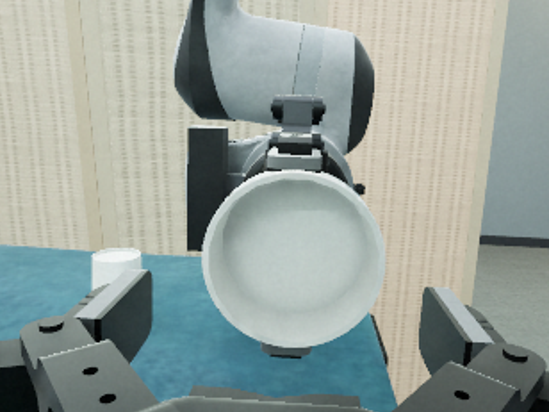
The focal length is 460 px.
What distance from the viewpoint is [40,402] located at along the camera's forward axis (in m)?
0.086

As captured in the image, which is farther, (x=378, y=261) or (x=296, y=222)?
(x=296, y=222)

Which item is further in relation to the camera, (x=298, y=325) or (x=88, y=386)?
(x=298, y=325)

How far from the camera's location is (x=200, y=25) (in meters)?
0.377

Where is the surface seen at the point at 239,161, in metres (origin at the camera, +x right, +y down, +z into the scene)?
(-0.026, -0.035, 0.354)

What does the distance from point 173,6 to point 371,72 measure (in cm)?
85.2

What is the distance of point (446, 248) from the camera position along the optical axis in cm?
130.3

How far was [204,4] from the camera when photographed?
1.210 feet

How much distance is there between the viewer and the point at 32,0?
41.69 inches

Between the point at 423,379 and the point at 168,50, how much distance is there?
1.171m

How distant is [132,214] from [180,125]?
0.845 ft

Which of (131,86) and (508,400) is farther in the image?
(131,86)

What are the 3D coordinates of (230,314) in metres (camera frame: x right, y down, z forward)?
(-0.018, 0.044, 0.191)

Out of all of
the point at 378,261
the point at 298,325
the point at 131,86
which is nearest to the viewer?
the point at 378,261

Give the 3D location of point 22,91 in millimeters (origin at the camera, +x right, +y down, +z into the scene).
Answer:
(-601, -274, 1112)

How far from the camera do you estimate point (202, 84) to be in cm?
39.2

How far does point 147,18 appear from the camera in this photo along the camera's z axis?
3.577ft

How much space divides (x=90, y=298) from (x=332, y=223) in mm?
108

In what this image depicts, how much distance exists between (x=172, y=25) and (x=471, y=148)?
2.768ft

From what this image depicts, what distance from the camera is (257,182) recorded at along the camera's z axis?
0.585 feet

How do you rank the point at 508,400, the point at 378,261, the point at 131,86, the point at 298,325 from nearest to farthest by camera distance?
the point at 508,400, the point at 378,261, the point at 298,325, the point at 131,86

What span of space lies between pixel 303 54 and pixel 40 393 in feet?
1.130

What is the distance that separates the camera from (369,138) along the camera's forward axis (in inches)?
48.94
